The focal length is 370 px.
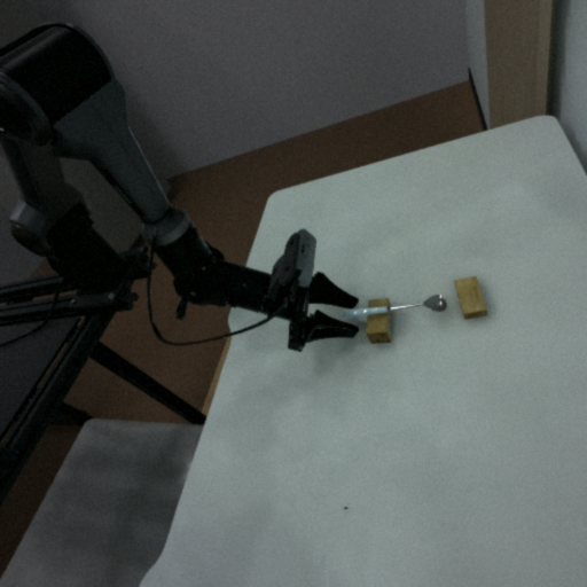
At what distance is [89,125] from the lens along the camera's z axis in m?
0.32

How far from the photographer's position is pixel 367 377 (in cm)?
50.2

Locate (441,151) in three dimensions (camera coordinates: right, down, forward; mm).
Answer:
(301, -287, 750)

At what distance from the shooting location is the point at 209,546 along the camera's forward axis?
44.7 centimetres

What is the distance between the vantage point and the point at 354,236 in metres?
0.69

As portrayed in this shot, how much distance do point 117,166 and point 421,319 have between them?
0.42 meters

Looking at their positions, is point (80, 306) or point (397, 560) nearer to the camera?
point (397, 560)

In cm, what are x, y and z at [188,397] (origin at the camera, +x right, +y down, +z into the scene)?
(-47.5, 47.0, 167.5)

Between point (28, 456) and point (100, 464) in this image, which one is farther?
point (100, 464)

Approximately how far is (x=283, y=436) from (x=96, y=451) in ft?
2.79

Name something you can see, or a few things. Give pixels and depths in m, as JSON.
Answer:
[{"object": "spoon", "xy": [433, 305], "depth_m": 0.499}, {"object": "wooden block", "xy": [470, 302], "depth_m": 0.492}]

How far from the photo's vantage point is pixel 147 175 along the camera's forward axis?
1.239 feet

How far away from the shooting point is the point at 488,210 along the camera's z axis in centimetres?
60.1

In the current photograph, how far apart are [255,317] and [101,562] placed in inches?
28.10

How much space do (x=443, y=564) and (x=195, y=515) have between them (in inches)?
11.81

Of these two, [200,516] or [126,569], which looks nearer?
[200,516]

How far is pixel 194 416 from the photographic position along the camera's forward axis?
1022mm

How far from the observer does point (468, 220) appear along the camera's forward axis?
60.5 centimetres
